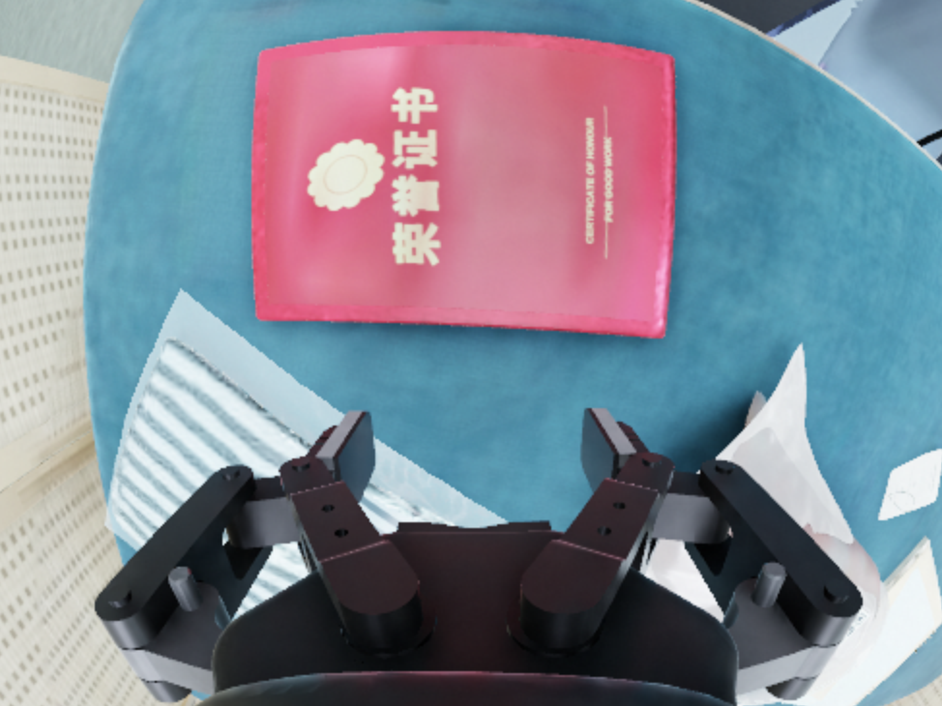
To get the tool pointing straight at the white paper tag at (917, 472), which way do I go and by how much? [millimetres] right 398mm, down 98mm
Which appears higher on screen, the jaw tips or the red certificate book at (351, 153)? the red certificate book at (351, 153)
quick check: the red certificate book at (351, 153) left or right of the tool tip left
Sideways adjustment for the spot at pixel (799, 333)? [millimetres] right 203mm
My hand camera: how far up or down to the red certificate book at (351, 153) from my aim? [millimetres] up 111mm
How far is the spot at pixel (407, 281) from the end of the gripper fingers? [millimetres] 103mm
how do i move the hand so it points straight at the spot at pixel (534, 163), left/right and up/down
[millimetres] right 27mm, up 104mm
